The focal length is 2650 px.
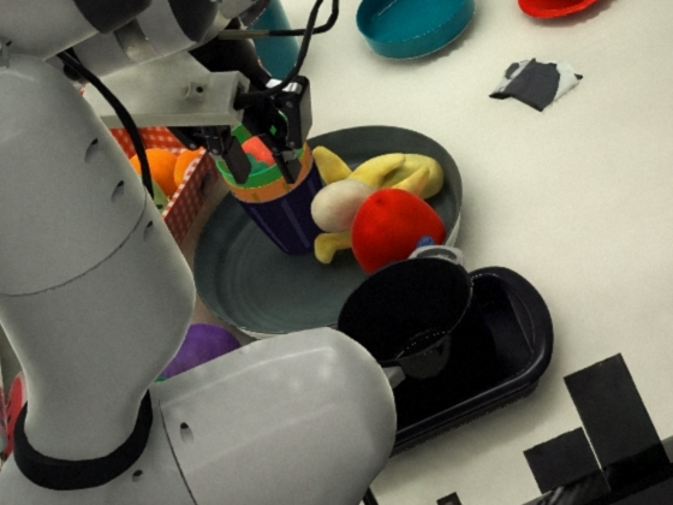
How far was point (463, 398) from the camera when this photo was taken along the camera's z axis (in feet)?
6.858

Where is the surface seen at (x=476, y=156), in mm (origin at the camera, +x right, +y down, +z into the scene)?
(124, -85, 2344)

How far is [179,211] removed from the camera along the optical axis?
7.556 ft

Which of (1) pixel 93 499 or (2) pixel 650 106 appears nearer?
(1) pixel 93 499

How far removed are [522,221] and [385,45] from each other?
0.944ft

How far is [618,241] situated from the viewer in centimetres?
220.1

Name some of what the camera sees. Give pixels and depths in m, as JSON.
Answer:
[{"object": "teal frying pan", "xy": [383, 18], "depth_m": 2.535}]

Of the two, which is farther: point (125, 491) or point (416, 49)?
point (416, 49)

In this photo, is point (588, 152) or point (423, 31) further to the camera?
point (423, 31)

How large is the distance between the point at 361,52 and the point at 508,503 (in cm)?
62.0

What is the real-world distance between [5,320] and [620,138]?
35.83 inches

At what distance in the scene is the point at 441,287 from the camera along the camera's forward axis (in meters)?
2.164

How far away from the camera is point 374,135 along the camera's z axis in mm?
2368

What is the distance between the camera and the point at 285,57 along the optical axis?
2511 mm

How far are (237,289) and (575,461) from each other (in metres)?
0.412

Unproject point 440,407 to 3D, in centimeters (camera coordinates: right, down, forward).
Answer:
(8.3, 12.3, 211.0)

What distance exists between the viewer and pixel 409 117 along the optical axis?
2419 mm

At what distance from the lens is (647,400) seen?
2062 millimetres
